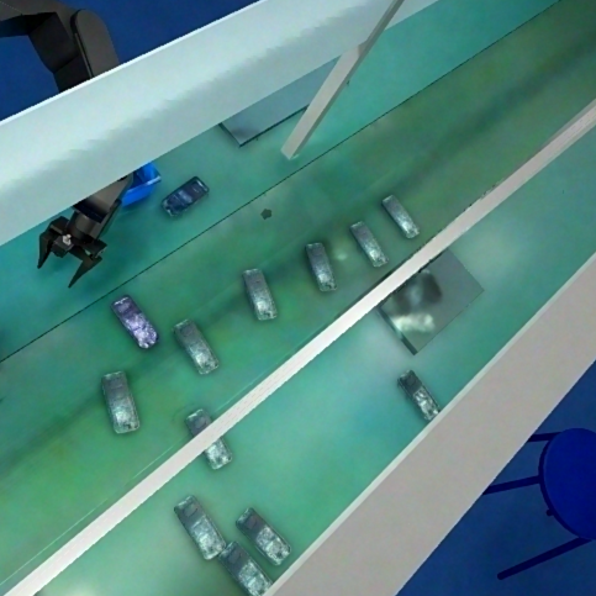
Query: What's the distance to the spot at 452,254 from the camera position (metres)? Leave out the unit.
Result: 1.92
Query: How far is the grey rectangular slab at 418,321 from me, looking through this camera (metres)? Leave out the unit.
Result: 1.81
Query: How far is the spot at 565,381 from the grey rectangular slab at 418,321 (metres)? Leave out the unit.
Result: 1.03
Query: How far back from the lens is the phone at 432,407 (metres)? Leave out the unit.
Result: 1.74
